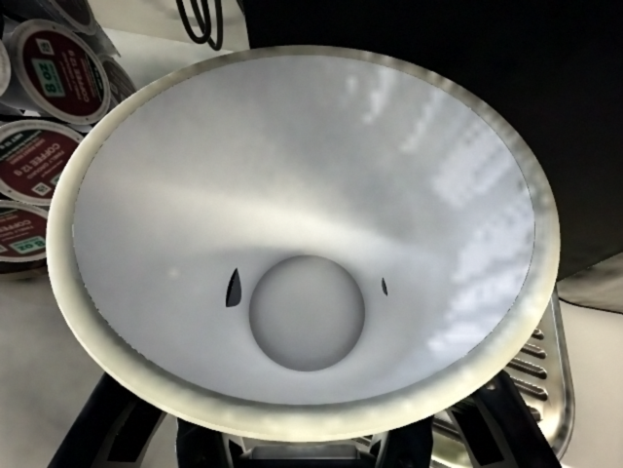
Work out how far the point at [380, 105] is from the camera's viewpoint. 3.1 in
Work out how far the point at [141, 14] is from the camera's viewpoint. 16.2 in
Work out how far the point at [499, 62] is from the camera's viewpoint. 3.5 in
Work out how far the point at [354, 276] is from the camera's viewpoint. 5.7 in
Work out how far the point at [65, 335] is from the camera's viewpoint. 7.1 in
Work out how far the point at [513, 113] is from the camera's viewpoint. 3.9 in
